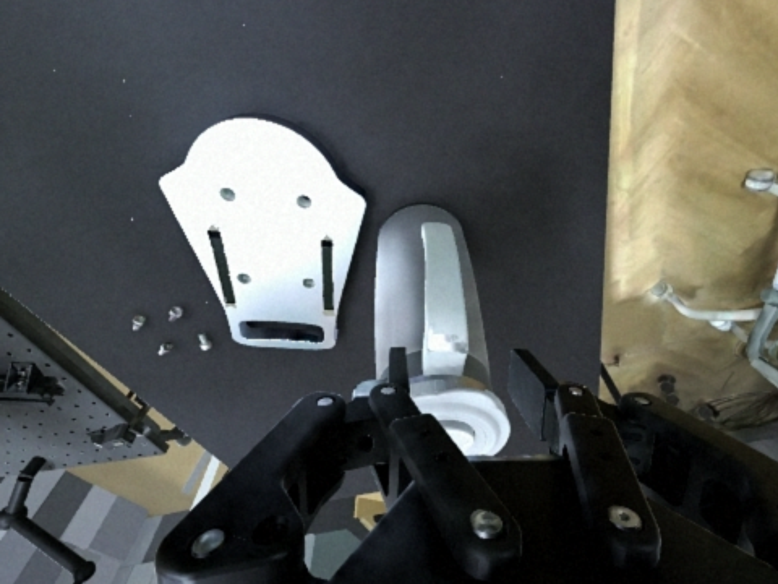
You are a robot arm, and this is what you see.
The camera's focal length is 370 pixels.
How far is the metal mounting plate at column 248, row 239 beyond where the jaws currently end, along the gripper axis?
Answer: Estimated 23.4 centimeters.
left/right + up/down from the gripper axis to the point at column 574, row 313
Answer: It's 21.5 centimeters to the right and 7.1 centimeters down.
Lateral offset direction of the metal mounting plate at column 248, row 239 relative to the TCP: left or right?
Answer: Hmm, left.
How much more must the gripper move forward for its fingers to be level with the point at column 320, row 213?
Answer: Roughly 21.9 centimeters ahead of the tips.
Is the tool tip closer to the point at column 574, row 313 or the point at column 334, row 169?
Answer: The answer is the point at column 334, row 169.
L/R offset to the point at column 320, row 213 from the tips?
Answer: It's 9.7 centimeters to the left.
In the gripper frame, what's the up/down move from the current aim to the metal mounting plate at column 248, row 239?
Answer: You need 3.7 centimeters up.
